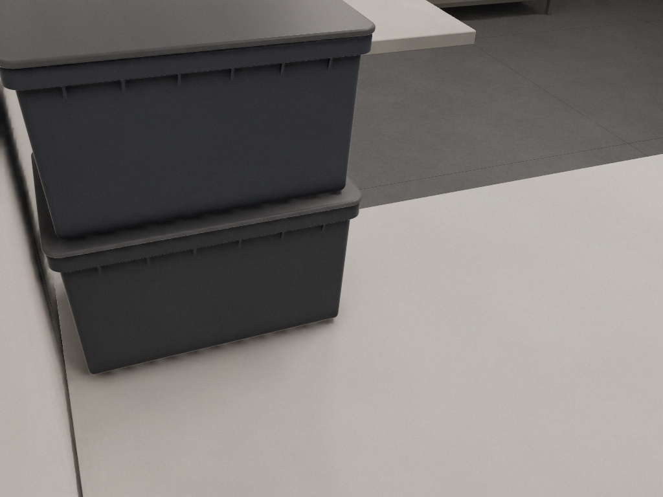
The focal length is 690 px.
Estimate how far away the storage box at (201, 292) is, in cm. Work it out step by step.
Actual size ≈ 21.6 cm
Edges: (72, 314), (343, 269)
Size in the image = sqrt((343 - 72)^2 + (314 - 269)^2) = 275 px
Distance from the camera = focal length * actual size / size in the image = 690 * 21.6 / 275 = 54.2 cm
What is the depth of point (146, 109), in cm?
43.3
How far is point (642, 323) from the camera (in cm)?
63.2
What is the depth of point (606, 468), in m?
0.50
